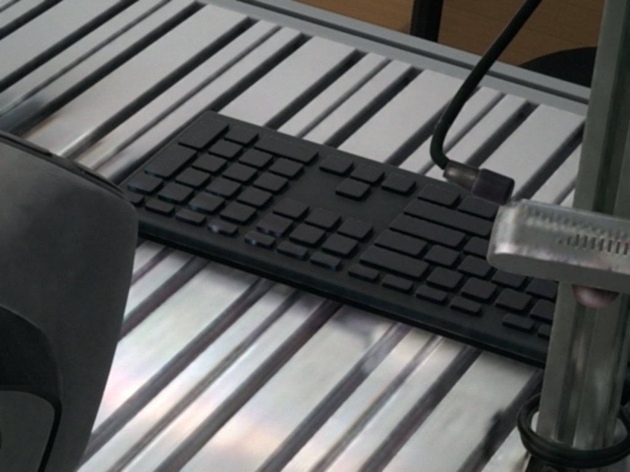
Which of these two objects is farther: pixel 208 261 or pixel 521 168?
pixel 521 168

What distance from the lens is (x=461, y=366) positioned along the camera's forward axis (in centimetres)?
111.7

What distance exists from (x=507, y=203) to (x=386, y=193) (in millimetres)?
329

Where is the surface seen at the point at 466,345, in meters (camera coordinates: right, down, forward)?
(0.078, 0.057, 1.113)

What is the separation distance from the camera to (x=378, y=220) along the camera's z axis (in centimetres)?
117.9

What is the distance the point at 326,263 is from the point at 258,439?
0.14 metres

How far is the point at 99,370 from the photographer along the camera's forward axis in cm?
65.7

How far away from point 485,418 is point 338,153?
0.780 feet

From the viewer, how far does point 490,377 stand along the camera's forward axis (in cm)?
109.0

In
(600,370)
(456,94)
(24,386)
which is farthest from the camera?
(600,370)

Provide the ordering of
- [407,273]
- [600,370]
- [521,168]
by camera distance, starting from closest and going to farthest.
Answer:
1. [600,370]
2. [407,273]
3. [521,168]

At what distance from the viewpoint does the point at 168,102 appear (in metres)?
1.31

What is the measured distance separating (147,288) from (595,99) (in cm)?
32.1

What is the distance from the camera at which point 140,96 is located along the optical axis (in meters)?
1.32

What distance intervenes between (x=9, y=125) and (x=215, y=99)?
0.426ft

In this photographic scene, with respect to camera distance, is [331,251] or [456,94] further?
[331,251]

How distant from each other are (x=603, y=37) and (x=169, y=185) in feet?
1.19

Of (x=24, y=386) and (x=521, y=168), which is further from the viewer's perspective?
(x=521, y=168)

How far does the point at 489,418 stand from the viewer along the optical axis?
105.9cm

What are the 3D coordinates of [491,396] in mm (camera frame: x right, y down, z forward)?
(88, 80, 1076)

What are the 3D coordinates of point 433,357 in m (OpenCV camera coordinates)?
(0.061, 0.062, 1.101)

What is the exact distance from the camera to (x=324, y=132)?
1296 millimetres

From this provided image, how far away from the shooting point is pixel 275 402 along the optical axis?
1.06 m
